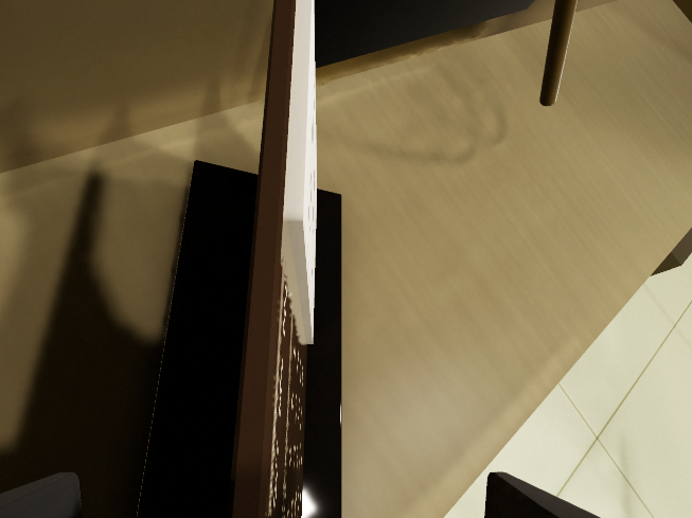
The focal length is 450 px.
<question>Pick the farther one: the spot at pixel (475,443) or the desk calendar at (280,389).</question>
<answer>the spot at pixel (475,443)</answer>
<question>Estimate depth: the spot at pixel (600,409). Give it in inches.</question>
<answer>48.7 in</answer>
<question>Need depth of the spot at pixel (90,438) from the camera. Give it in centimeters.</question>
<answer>15.9 cm</answer>
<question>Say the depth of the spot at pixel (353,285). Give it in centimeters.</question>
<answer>23.3 cm</answer>
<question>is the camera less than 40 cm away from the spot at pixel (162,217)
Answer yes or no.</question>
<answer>yes</answer>
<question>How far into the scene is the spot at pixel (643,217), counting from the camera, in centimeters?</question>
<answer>37.6 cm</answer>
